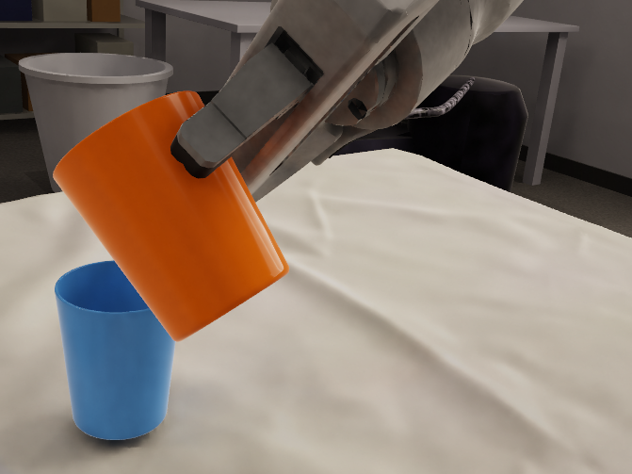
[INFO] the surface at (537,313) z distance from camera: 59.7 cm
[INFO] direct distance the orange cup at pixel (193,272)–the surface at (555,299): 42.7 cm
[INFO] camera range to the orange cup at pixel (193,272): 27.2 cm
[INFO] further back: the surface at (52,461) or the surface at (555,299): The surface at (555,299)
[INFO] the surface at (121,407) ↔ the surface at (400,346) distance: 20.9 cm
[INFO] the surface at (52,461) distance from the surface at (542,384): 30.1 cm
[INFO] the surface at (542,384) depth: 49.9 cm
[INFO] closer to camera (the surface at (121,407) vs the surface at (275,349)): The surface at (121,407)
